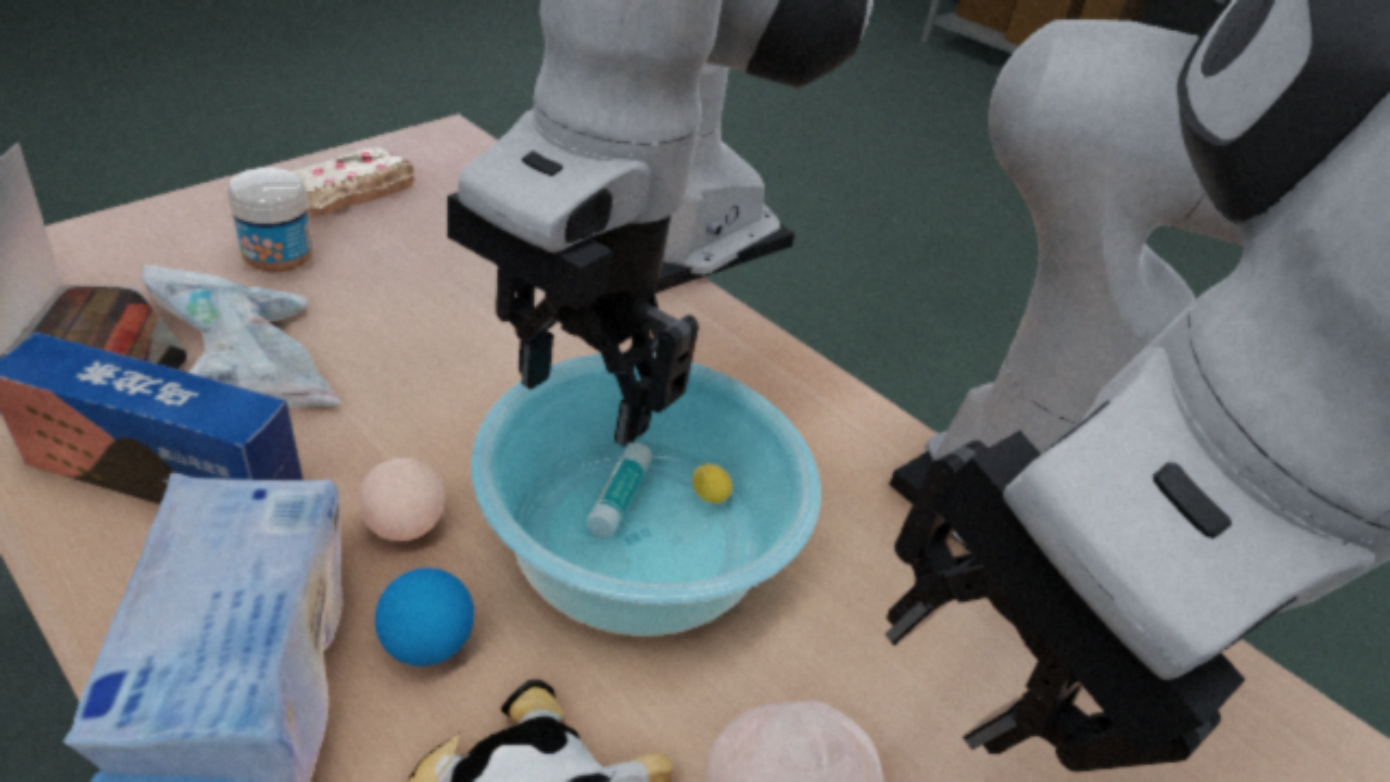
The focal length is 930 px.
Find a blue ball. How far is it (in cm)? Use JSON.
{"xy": [439, 622], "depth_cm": 58.0}
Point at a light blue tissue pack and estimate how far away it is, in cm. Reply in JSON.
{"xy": [250, 648], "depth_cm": 50.9}
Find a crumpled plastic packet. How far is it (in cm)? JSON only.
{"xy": [248, 342], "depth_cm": 78.0}
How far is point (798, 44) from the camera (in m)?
0.505
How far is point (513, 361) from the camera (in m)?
0.865
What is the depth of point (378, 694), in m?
0.593
